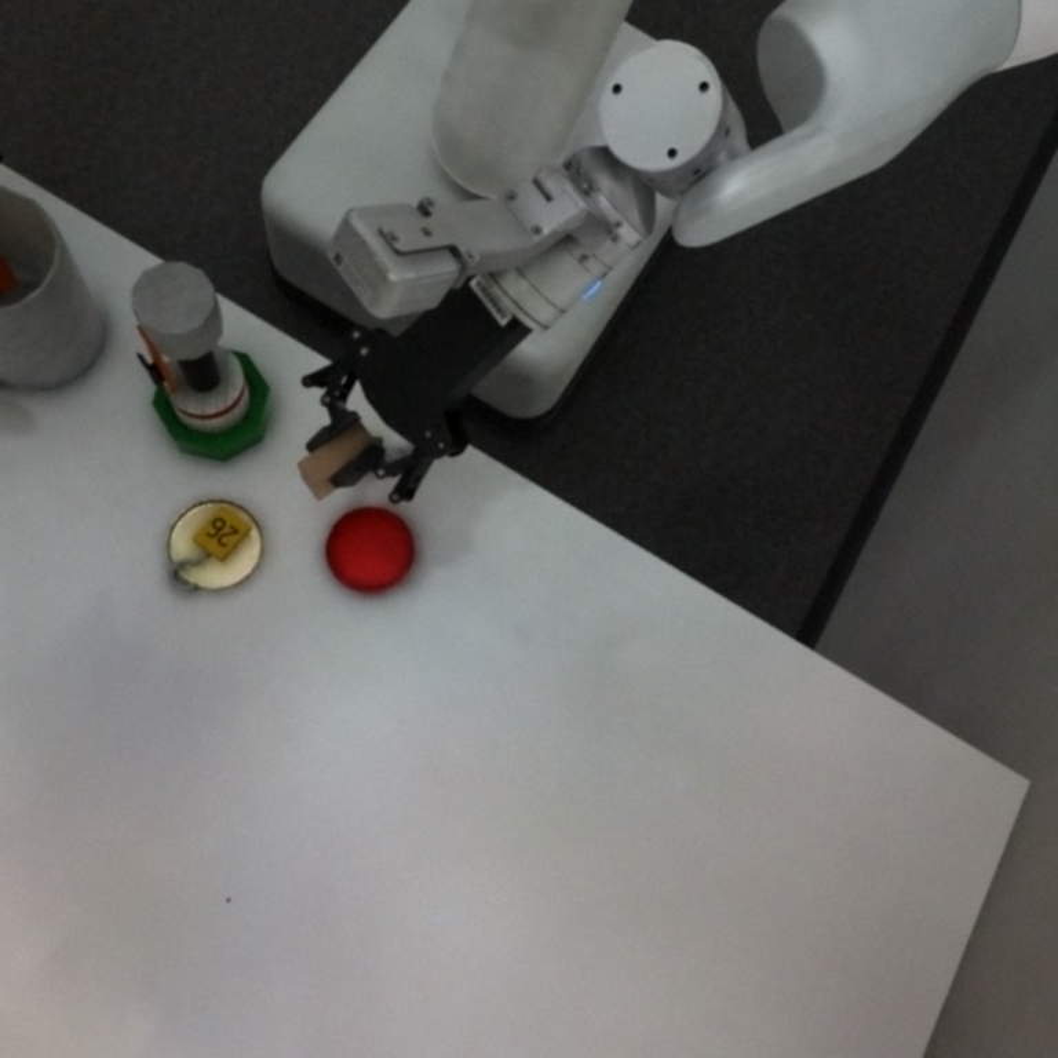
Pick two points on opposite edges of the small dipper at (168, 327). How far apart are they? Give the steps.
Physical size ~ 4.8 cm
Edges: (139, 330), (222, 322)
Size in pixels = sqrt((222 - 139)**2 + (330 - 322)**2) = 83 px
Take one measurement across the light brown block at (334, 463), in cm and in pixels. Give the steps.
Physical size ~ 4.8 cm
Edges: (305, 483), (373, 438)
Size in pixels = sqrt((373 - 305)**2 + (483 - 438)**2) = 82 px
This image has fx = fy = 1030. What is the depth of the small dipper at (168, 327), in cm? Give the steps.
Depth = focal length * physical size / size in pixels = 1030 * 4.8 / 83 = 59.6 cm
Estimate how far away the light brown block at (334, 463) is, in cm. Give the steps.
Depth = focal length * physical size / size in pixels = 1030 * 4.8 / 82 = 60.3 cm
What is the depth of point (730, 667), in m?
0.766
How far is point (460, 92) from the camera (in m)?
1.235
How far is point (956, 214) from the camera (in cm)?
182.1
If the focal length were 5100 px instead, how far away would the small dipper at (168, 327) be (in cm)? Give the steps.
Depth = focal length * physical size / size in pixels = 5100 * 4.8 / 83 = 294.9 cm
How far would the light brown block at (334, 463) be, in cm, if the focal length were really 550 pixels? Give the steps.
Depth = focal length * physical size / size in pixels = 550 * 4.8 / 82 = 32.2 cm
